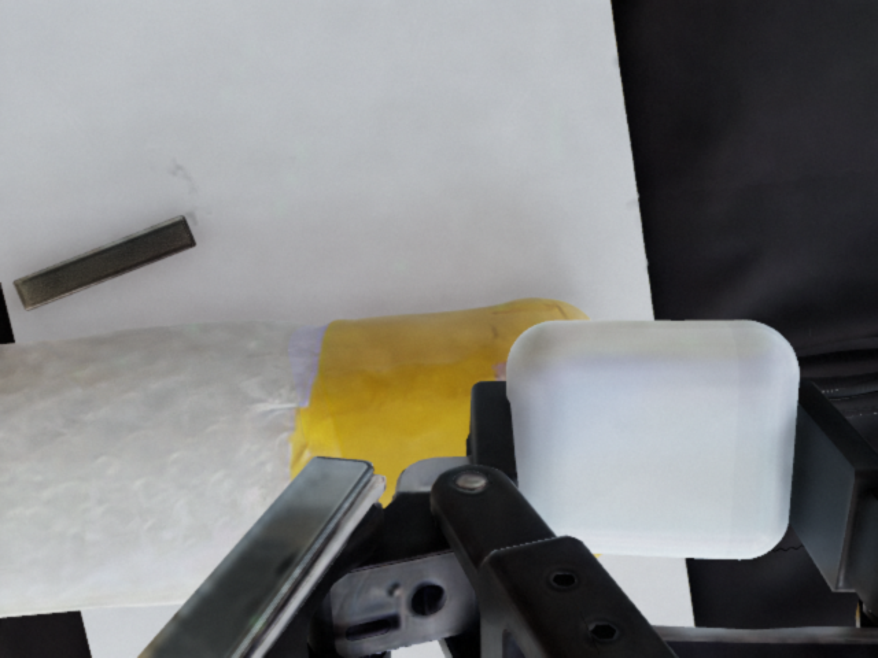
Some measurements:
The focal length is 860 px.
(1) Straight-line distance, gripper fingertips to point (478, 183)? [inches] Use a full sentence.
Solution: The distance from the fingertips to point (478, 183) is 4.5 inches.
(2) Which is in closer range of the fingertips, the flat dark bar at pixel (55, 278) or point (785, 307)? Use a full sentence.
Solution: Comparing the flat dark bar at pixel (55, 278) with point (785, 307), the fingertips are nearer to point (785, 307).
(3) How long is a straight line from the fingertips to point (666, 89)? [inches] Tell me briefly.
Solution: Distance from the fingertips to point (666, 89): 5.2 inches.
